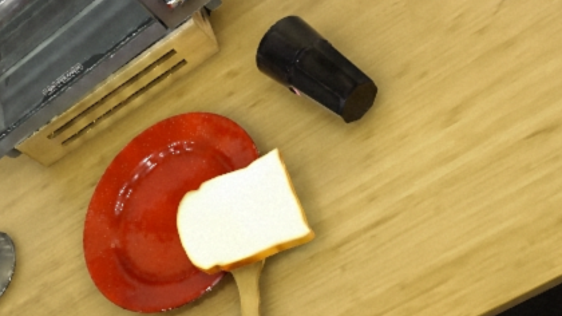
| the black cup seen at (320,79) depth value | 85.0 cm. |
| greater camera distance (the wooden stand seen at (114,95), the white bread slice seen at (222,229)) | The wooden stand. |
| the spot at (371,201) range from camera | 82.2 cm. |
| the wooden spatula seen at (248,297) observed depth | 80.4 cm. |
